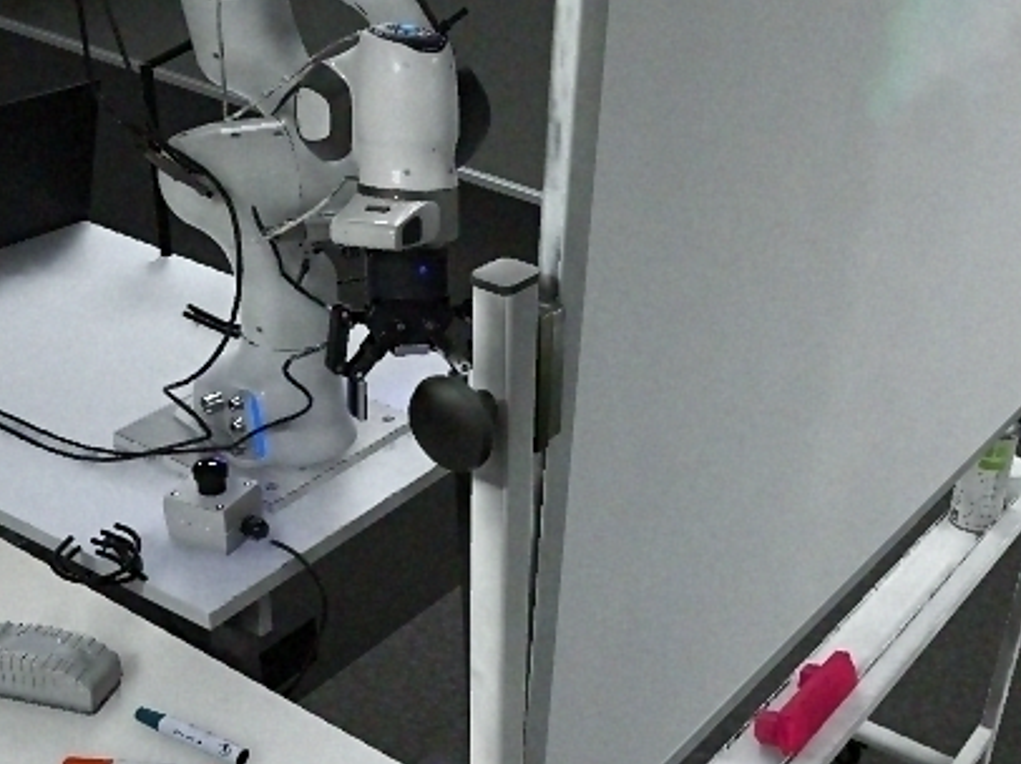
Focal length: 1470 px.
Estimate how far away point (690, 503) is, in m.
1.017
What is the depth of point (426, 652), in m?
2.648
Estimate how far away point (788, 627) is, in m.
1.307
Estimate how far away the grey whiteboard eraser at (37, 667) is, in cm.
136.0
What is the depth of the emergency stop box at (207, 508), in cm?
152.8
